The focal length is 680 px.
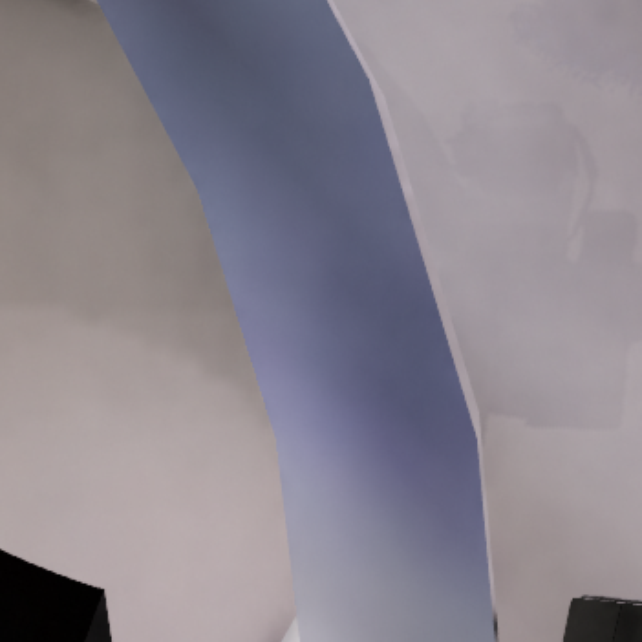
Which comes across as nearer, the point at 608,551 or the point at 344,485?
the point at 344,485

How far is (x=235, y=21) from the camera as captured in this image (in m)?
0.07

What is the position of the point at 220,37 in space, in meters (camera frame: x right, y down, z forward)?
(-0.011, -0.031, 0.075)

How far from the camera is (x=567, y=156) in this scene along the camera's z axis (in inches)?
6.97

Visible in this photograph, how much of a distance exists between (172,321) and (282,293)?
0.412 feet

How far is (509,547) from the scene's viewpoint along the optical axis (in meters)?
0.20

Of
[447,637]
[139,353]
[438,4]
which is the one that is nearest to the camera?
[447,637]

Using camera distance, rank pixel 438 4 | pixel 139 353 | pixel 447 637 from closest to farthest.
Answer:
pixel 447 637 → pixel 438 4 → pixel 139 353

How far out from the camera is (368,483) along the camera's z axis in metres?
0.08

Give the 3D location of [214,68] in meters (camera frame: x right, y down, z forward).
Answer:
(-0.012, -0.028, 0.076)

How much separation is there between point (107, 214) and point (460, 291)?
0.10 metres

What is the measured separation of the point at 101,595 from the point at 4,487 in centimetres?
23.2

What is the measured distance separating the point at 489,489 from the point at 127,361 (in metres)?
0.11

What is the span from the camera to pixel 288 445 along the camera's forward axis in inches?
3.31

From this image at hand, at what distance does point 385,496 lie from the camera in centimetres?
7.7

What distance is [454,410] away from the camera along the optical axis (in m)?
0.07

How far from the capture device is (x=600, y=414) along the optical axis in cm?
18.4

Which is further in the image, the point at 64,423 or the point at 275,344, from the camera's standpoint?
the point at 64,423

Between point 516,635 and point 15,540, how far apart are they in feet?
0.52

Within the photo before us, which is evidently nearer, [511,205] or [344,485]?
[344,485]

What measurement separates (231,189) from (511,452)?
0.453 feet

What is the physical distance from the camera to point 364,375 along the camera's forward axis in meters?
0.07

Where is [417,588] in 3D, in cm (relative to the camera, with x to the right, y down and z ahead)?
(1.1, 3.0, 7.6)
